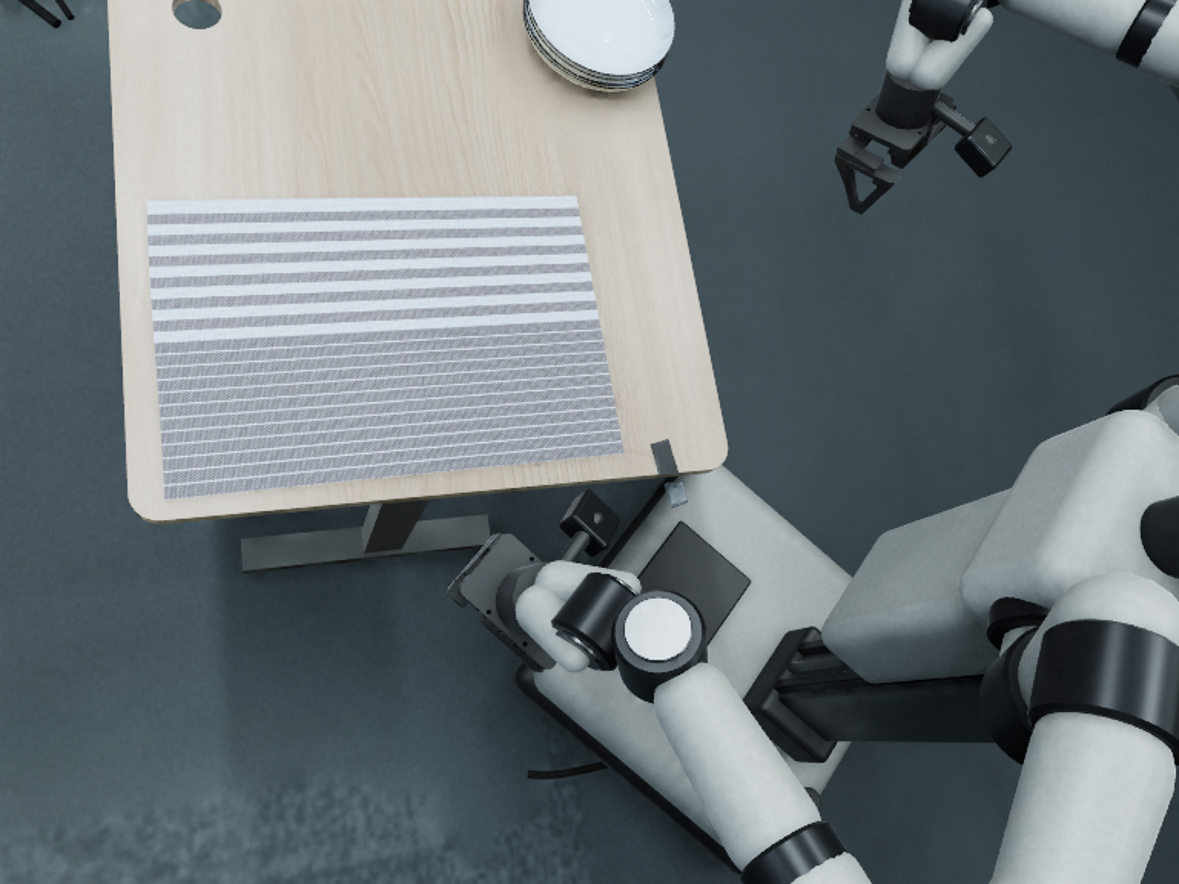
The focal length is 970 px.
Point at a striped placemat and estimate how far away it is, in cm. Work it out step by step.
Pixel: (355, 362)
Opposite edges: (155, 350), (598, 319)
Apparent size = √((598 - 155)² + (350 - 319)²) = 444 px
Real size ≈ 44.4 cm
Depth = focal length · real size / apparent size = 970 · 44.4 / 444 = 97.0 cm
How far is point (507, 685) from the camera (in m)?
1.579
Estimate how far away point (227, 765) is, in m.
1.432
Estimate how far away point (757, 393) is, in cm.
186.7
